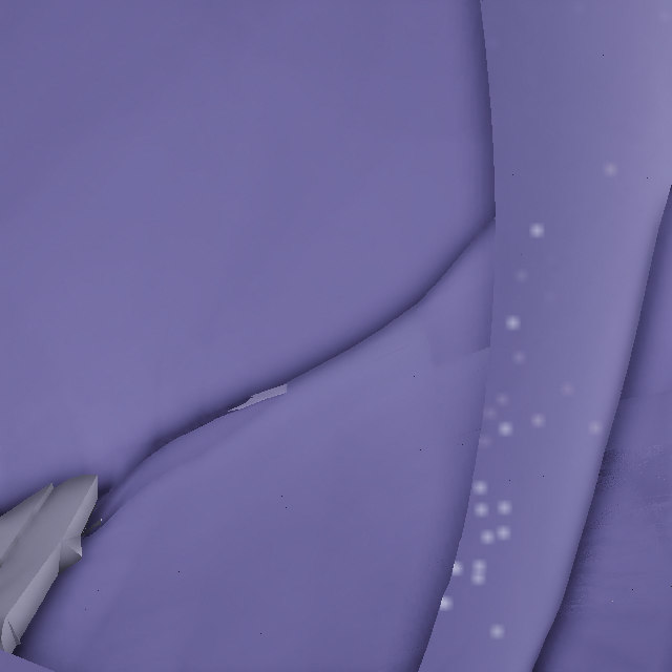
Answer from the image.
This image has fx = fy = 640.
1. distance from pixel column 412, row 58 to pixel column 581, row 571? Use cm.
About 3.4 centimetres.
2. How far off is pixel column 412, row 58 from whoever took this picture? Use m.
Estimated at 0.043 metres.
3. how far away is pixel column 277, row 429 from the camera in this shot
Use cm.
4.4 centimetres.
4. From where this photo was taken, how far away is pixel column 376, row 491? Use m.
Its depth is about 0.033 metres.
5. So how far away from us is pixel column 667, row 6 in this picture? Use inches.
Pixel column 667, row 6 sits about 1.2 inches away.
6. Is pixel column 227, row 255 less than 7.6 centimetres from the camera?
yes
